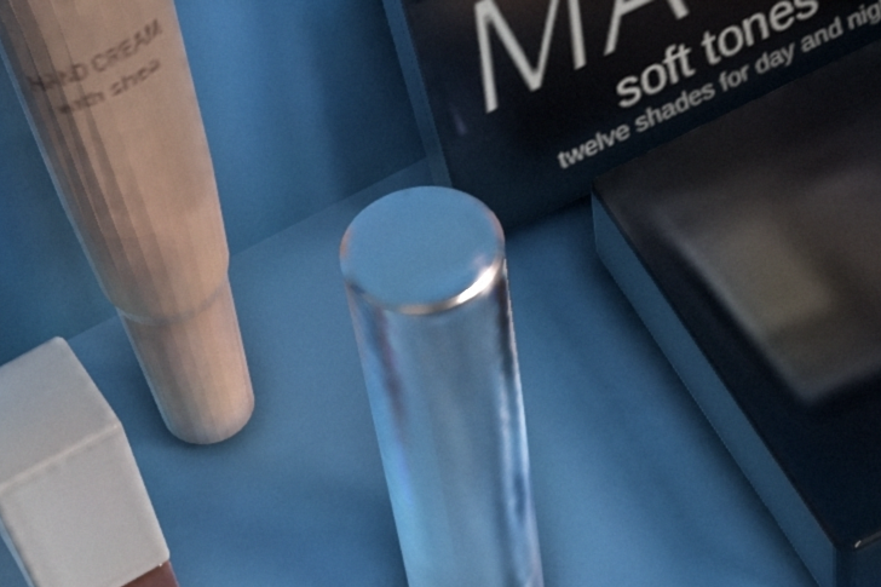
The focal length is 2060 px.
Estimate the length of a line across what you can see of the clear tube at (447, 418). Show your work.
Physical span ≈ 1.7 cm
Opposite edges: (375, 427), (523, 409)
Span in pixels = √((523 - 375)² + (427 - 409)²) = 149 px
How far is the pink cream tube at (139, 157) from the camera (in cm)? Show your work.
Physical span ≈ 2.0 cm
Opposite edges: (57, 192), (204, 131)
Span in pixels = √((204 - 57)² + (192 - 131)²) = 159 px
Distance from the camera = focal length × physical span / span in pixels = 2060 × 2.0 / 159 = 25.9 cm
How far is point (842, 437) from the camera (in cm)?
26.1
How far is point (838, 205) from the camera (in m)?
0.283
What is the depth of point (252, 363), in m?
0.305
